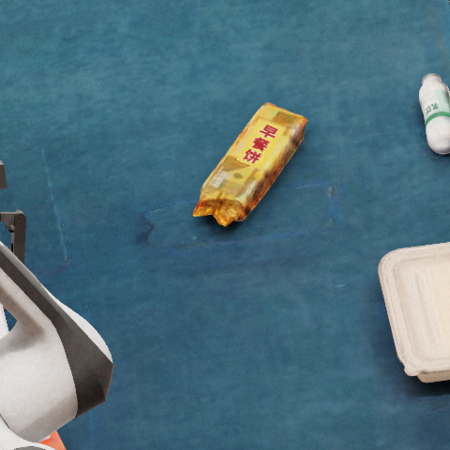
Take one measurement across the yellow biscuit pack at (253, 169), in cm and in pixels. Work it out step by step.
Physical size ~ 6.7 cm
Edge pixels: (228, 151), (272, 183)
Apparent size = sqrt((272 - 228)**2 + (183 - 151)**2) = 54 px
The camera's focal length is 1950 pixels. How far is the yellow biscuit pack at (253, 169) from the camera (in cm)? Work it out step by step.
Distance from the camera = focal length * physical size / apparent size = 1950 * 6.7 / 54 = 241.9 cm
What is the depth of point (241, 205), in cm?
232.6
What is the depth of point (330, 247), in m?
2.308
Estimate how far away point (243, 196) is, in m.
2.326
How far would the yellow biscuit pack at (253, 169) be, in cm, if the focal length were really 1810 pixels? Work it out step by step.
Distance from the camera = focal length * physical size / apparent size = 1810 * 6.7 / 54 = 224.6 cm
